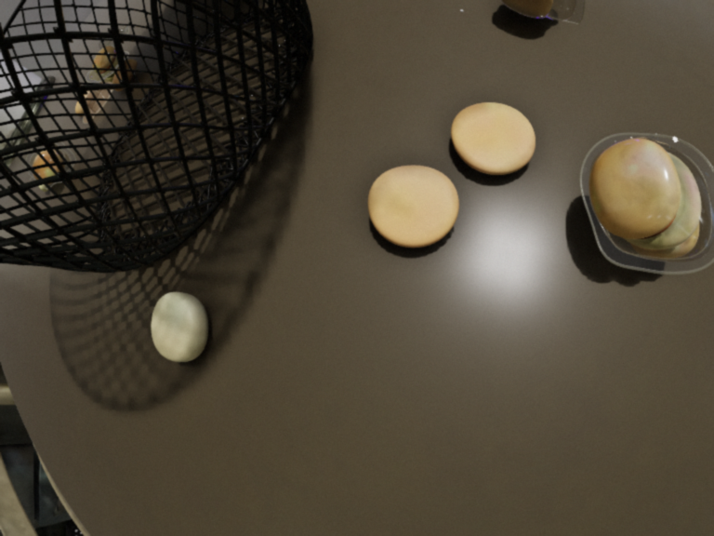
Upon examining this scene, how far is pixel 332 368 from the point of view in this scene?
0.276 feet

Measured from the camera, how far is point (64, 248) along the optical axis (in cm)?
6.3

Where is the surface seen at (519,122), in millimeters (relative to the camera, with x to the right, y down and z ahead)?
(46, -41, 79)

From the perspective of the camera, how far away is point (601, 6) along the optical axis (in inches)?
3.36

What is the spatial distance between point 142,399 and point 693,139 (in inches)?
8.90

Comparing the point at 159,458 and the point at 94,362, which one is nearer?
the point at 159,458

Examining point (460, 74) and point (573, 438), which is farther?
point (460, 74)

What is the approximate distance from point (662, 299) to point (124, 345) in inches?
7.38

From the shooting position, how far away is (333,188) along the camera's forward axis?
97 mm

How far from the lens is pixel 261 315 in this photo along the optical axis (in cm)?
9.3

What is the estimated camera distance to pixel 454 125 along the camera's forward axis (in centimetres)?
8.4

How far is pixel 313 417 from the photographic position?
0.270ft

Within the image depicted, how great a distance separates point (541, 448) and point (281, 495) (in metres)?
0.073

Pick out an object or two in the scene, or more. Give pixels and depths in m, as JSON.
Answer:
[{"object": "black wire basket", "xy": [39, 248], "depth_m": 0.055}, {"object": "cream disc", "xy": [413, 220], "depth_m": 0.080}]

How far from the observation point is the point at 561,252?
0.074 meters

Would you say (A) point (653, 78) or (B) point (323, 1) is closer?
(A) point (653, 78)

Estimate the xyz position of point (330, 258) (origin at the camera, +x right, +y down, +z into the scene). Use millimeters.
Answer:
(-7, -3, 91)

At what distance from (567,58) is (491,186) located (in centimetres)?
6.7
